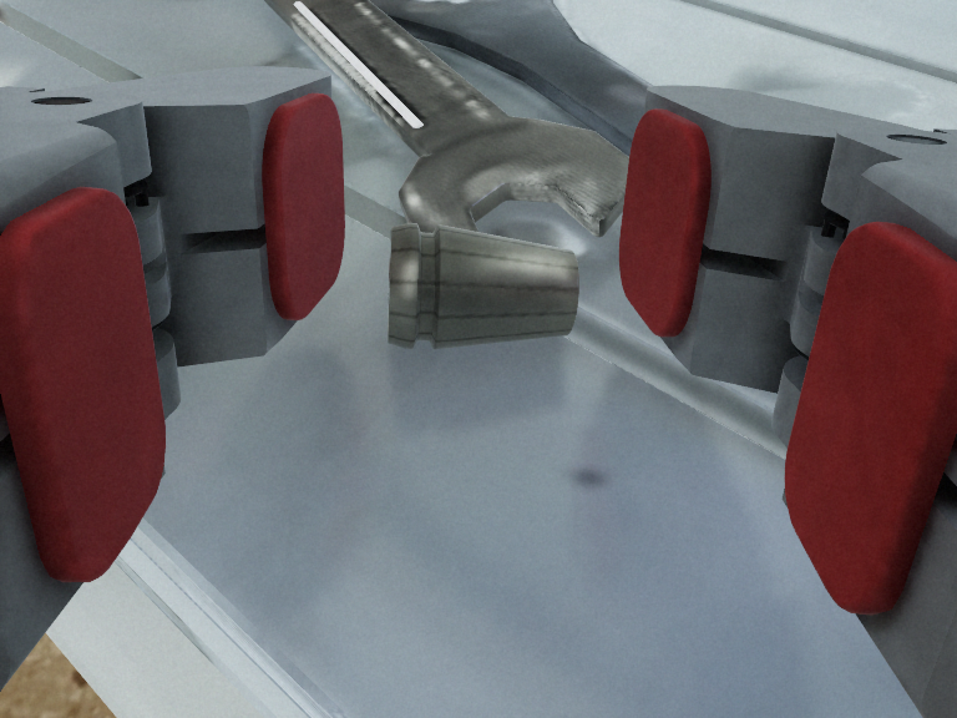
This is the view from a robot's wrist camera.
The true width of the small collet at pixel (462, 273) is 0.8 in.
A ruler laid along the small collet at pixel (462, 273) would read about 1.3 in.
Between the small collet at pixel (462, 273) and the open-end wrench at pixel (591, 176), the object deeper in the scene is the open-end wrench.
